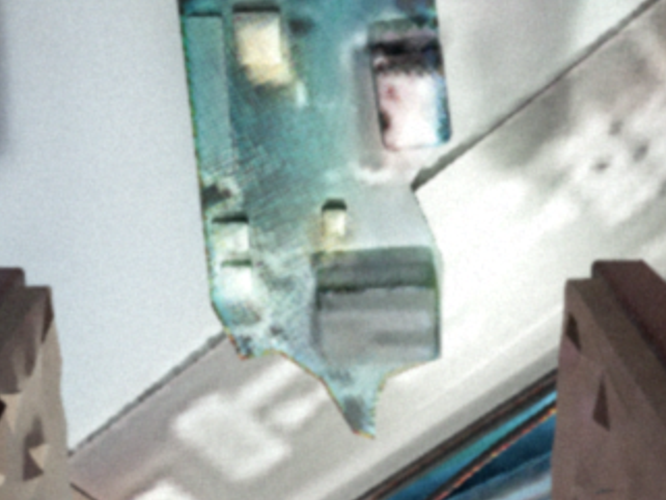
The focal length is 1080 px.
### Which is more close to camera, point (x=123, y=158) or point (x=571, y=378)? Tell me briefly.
point (x=571, y=378)

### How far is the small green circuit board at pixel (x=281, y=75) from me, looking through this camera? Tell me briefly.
About 79 mm.

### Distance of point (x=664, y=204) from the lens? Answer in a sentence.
That's 87 mm.

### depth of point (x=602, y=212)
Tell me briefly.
Approximately 88 mm.

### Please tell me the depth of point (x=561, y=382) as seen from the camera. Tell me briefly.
Somewhere near 69 mm.

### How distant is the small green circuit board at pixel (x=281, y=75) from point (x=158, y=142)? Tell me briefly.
About 12 mm, straight-line.

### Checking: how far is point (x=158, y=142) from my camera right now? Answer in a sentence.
It's 85 mm away.

